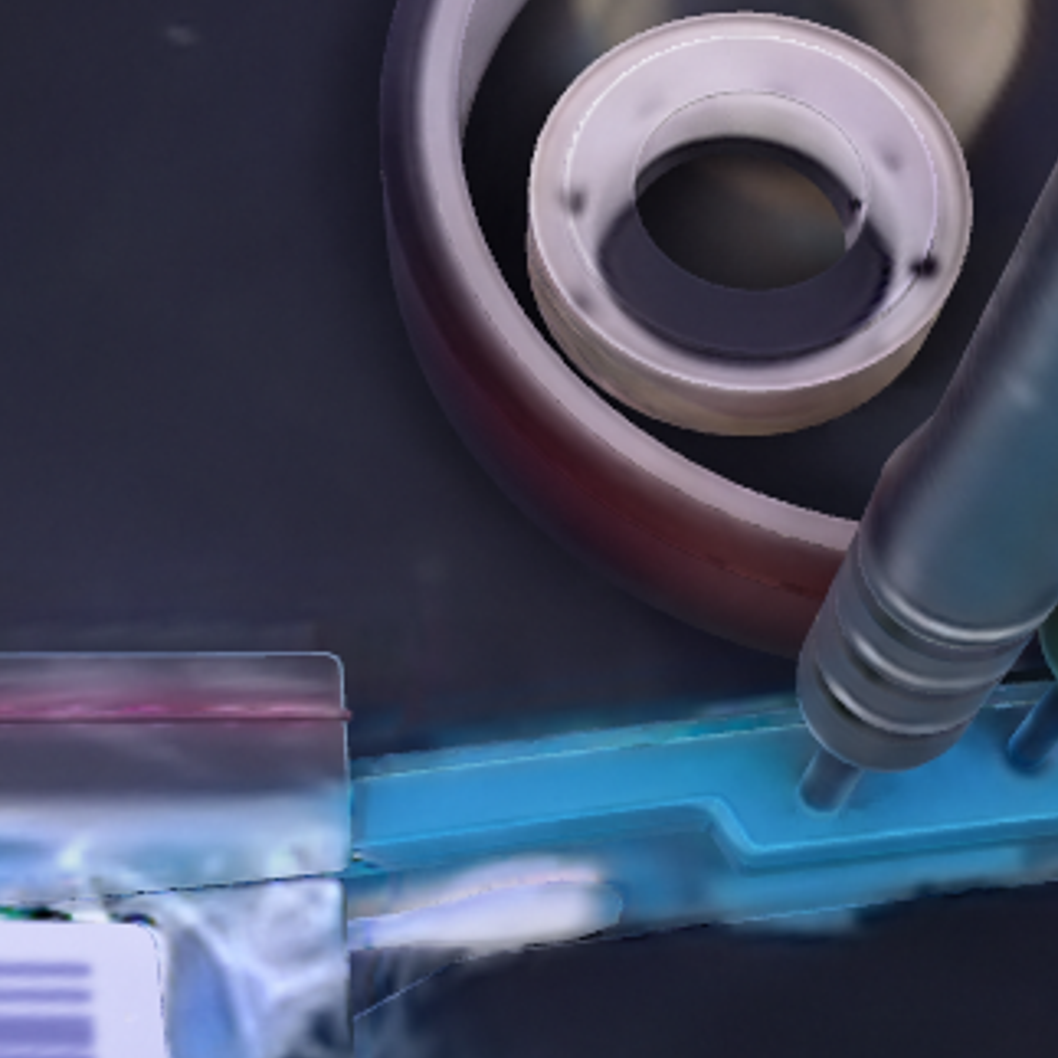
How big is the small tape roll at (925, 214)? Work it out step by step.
True size ~ 3.7 cm
Opposite edges: (527, 224), (972, 224)
Apparent size = 972 - 527 = 445 px
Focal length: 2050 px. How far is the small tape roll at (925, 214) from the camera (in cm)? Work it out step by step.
Distance = focal length * true size / apparent size = 2050 * 3.7 / 445 = 17.0 cm
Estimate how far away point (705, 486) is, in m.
0.158
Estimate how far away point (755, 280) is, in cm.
18.3
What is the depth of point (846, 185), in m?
0.180
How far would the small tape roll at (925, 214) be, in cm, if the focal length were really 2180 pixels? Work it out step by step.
Distance = focal length * true size / apparent size = 2180 * 3.7 / 445 = 18.1 cm
